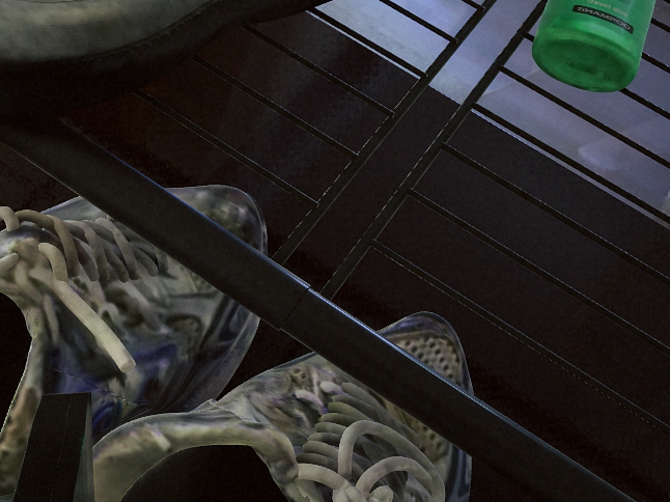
Which way is pixel (46, 45) from the gripper, left or right? Format: JSON Answer: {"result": "left"}
What's the depth to the black metal shoe rack at (258, 290)? (Unit: centimeters) Round it. Format: JSON Answer: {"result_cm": 30}
Along the gripper's forward direction, how far do the fingertips have left to pixel (46, 45)? (Unit: centimeters) Round it. Format: JSON Answer: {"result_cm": 14}
As the gripper's camera sees it, which way, up or down, to aim at pixel (46, 45)? Format: JSON Answer: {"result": "up"}
